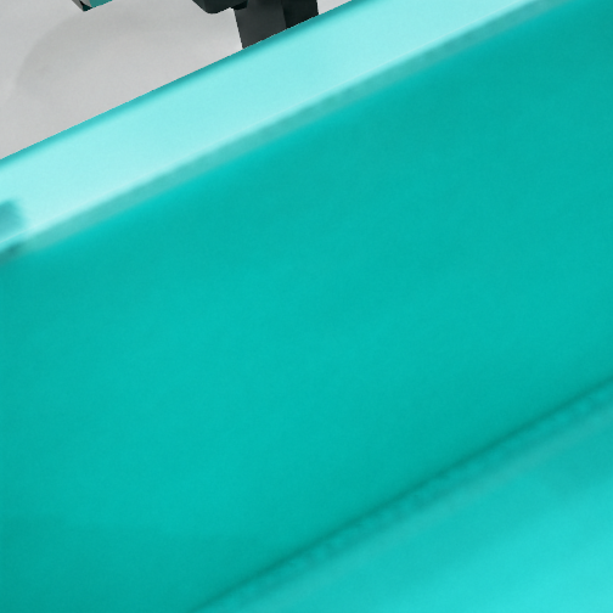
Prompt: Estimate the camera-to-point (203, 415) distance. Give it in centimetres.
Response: 35.4

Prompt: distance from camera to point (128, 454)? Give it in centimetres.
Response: 34.9

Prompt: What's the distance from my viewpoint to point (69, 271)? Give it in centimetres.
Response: 30.9

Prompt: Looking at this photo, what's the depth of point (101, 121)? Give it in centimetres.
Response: 31.4

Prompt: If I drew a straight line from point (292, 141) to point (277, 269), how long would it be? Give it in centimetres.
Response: 3.0

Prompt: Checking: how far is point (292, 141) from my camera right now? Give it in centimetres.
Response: 31.9

